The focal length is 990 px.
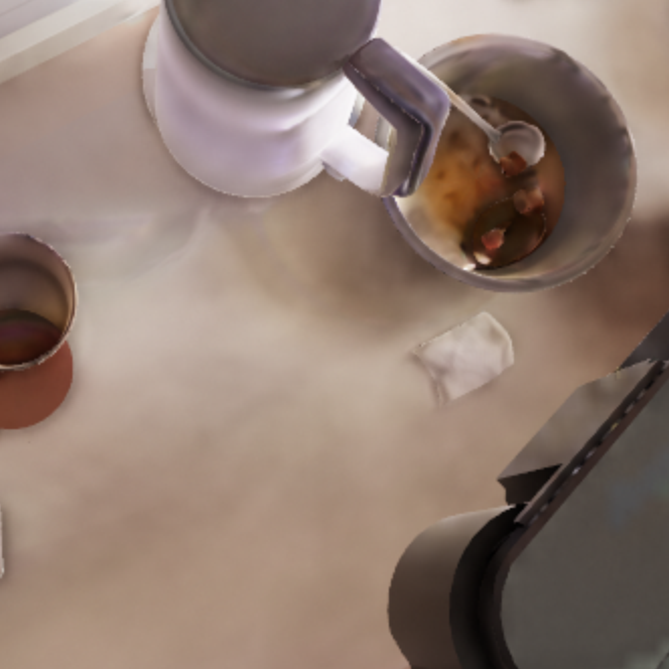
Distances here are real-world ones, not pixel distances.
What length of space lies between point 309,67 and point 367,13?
50 mm

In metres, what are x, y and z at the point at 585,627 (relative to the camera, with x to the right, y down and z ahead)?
(0.104, 0.122, 0.426)

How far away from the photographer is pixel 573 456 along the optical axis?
1.500ft

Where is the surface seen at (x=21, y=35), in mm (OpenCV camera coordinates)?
(-251, -240, 774)

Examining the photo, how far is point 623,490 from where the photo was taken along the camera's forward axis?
44.6 centimetres

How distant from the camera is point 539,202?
85.3 centimetres

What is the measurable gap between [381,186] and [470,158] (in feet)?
0.619

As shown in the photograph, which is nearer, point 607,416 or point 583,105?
point 607,416

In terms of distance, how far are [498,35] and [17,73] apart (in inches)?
15.68

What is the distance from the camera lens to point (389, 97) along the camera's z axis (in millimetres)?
594

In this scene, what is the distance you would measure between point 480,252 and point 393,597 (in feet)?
1.331

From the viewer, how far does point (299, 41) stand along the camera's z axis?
590mm

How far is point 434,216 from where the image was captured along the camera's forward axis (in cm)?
84.9

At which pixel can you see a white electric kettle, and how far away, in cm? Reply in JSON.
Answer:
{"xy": [244, 53], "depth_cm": 58.5}

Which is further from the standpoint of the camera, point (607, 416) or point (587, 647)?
point (607, 416)

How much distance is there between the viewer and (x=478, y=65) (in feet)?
2.746

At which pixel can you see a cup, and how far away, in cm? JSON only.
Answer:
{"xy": [7, 323], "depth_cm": 77.3}

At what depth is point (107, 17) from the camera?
803 mm

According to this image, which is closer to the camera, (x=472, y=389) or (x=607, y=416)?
(x=607, y=416)
